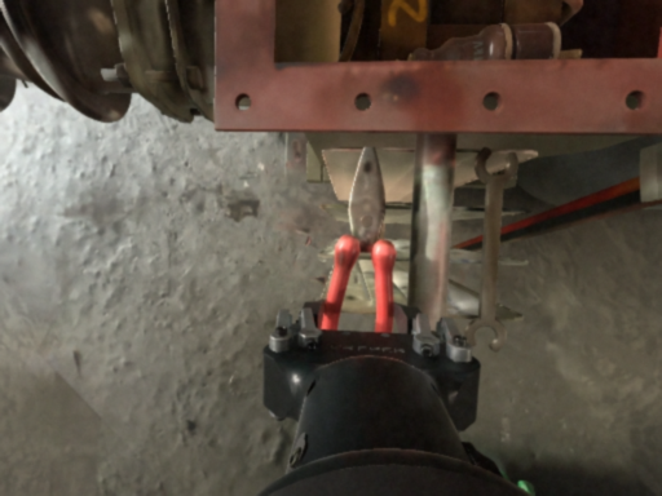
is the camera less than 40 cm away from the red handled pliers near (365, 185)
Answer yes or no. yes
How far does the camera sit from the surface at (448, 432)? 6.3 cm
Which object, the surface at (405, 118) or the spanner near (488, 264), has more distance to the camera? the spanner near (488, 264)
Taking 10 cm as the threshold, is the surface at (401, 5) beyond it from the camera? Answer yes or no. yes
